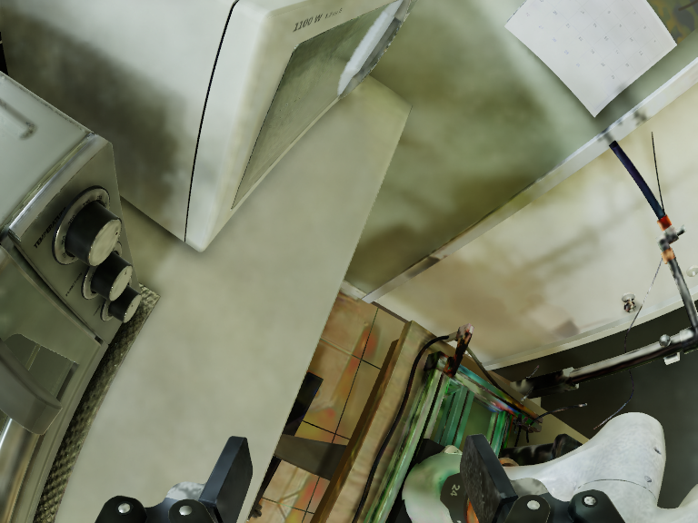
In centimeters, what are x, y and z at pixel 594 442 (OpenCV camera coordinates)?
(29.7, 21.9, 28.2)

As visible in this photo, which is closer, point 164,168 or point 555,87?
point 164,168

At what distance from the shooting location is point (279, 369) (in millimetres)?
366

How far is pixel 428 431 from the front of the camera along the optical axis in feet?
1.777

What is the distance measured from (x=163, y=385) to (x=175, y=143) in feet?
0.792

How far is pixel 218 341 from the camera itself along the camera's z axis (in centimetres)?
34.6

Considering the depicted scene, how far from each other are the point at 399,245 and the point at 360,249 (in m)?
0.170

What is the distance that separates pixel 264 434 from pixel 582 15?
0.905 m

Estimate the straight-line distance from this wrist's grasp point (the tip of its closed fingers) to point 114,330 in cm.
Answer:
26.3

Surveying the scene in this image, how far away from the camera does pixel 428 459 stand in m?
0.495

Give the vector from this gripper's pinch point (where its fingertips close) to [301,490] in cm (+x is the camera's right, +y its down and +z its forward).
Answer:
(-19.1, 82.5, 95.5)

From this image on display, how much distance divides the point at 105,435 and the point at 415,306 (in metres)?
1.415

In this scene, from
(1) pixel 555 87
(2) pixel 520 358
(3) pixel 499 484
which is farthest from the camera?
(2) pixel 520 358

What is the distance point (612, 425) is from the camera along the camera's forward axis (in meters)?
0.285

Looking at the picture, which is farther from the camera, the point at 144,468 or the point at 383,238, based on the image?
the point at 383,238

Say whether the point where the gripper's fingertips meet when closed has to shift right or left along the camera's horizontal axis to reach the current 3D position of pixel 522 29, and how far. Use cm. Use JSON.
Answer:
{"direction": "right", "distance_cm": 35.6}

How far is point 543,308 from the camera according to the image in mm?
1237

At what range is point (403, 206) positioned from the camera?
1.064 m

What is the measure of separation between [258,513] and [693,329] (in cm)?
135.4

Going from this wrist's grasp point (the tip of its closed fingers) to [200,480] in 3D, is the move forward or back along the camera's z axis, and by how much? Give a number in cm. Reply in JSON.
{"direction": "forward", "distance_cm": 14.3}

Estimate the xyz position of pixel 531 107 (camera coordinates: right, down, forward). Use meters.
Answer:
(0.438, -0.370, 0.658)

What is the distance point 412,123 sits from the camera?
81.7 centimetres

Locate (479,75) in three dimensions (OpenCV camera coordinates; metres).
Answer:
(0.303, -0.432, 0.650)

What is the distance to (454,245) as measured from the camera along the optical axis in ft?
3.615

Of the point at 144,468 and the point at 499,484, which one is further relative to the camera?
the point at 144,468

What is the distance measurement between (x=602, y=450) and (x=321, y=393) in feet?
3.834

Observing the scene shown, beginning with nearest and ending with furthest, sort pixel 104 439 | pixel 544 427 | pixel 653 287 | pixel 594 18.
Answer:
pixel 104 439 → pixel 594 18 → pixel 544 427 → pixel 653 287
